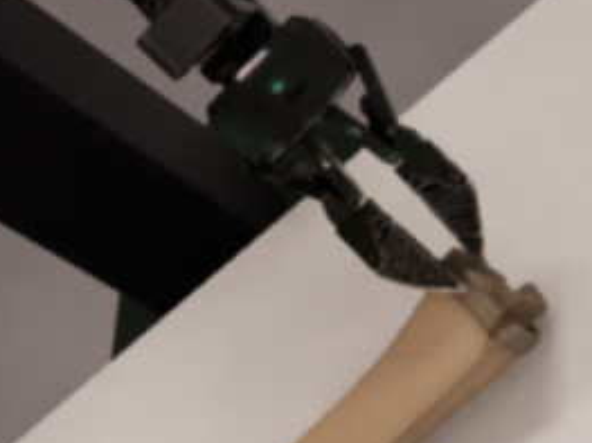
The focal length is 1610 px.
i need the depth for the brown towel at (x=428, y=365)
Roughly is fine.

roughly 0.9 m

which is deeper the spot at pixel (x=28, y=365) or the spot at pixel (x=268, y=291)

the spot at pixel (x=28, y=365)

Which one is more distant from the lens: the spot at pixel (x=102, y=102) or the spot at pixel (x=3, y=360)?

the spot at pixel (x=3, y=360)

How much distance separates the camera from the spot at pixel (x=545, y=250)? Roughly is fine.

roughly 1.0 m

Find the distance between the spot at pixel (x=70, y=365) and the camera. Roughly is fine.

roughly 2.4 m

